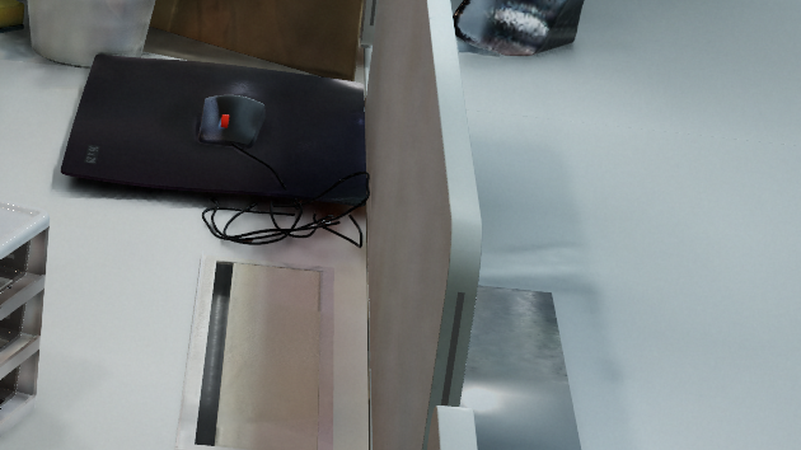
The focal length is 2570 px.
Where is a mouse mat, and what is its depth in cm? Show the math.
Position in the image: (323, 117)
Endpoints: (75, 116), (364, 140)
Size in the image = √((364 − 75)² + (140 − 116)²) = 290 px
Real size ≈ 28.8 cm
Distance = focal length × real size ÷ size in the image = 2570 × 28.8 ÷ 290 = 255.2 cm
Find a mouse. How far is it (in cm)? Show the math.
Position in the image: (237, 121)
Endpoints: (202, 117), (263, 124)
Size in the image = √((263 − 202)² + (124 − 117)²) = 61 px
Real size ≈ 6.1 cm
Distance = focal length × real size ÷ size in the image = 2570 × 6.1 ÷ 61 = 257.0 cm
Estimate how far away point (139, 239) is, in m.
2.31
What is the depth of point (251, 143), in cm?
250.8
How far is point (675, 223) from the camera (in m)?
2.54
